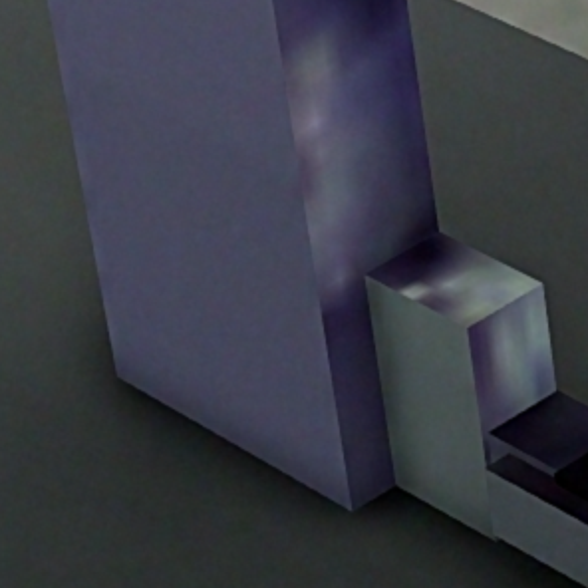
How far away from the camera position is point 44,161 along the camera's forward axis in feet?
2.881

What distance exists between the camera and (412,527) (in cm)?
76.5

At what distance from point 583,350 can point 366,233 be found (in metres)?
0.066

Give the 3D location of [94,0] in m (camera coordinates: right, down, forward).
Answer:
(-0.032, -0.047, 0.762)

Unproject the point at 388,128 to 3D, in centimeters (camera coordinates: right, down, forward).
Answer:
(1.5, -2.6, 74.5)

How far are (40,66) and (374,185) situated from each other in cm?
17.4

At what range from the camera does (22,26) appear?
3.027 ft

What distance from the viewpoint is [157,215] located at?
77.7cm

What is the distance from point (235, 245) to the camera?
2.499 ft

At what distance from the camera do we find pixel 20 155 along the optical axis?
34.69 inches

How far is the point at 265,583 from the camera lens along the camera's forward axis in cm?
75.8

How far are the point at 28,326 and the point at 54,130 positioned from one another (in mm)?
67

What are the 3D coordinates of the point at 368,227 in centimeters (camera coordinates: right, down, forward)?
(1.2, -1.1, 75.0)

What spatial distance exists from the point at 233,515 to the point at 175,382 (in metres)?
0.033

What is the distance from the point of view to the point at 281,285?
2.480ft

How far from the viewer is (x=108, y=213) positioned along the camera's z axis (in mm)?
790
